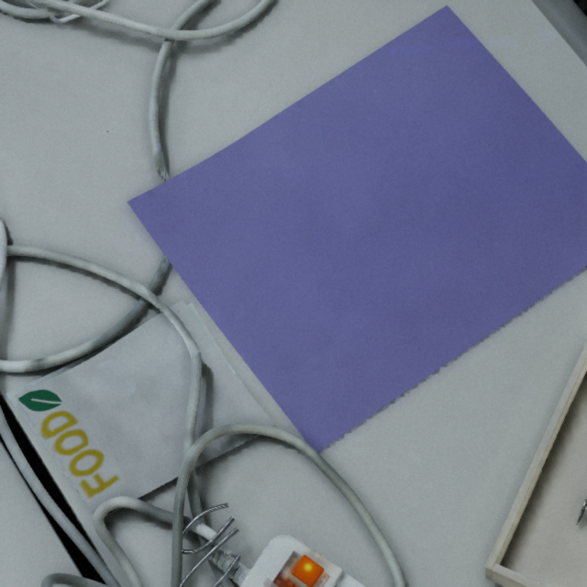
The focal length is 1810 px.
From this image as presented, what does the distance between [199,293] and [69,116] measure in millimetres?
201

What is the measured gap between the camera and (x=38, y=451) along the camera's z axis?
4.584 feet

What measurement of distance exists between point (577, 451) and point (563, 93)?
1.046 ft

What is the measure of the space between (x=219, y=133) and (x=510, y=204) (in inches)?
9.80

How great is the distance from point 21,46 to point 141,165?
0.159m

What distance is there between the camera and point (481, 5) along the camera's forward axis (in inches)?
61.20

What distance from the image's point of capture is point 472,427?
139.6 centimetres

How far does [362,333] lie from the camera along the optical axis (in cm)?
142.9

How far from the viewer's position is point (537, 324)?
143.1 centimetres

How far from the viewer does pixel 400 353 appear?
1.421 m

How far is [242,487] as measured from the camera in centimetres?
138.1

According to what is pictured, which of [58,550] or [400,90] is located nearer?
[58,550]

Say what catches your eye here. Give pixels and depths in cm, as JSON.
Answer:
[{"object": "white power strip", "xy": [290, 552], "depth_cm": 130.7}, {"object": "purple placemat", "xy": [370, 240], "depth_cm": 146.2}]

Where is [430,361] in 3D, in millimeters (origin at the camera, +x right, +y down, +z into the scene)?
(108, 54, 1417)

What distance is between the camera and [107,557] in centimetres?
136.1

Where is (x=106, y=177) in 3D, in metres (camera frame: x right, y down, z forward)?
(-0.155, -0.096, 1.495)

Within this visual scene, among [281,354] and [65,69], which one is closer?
[281,354]
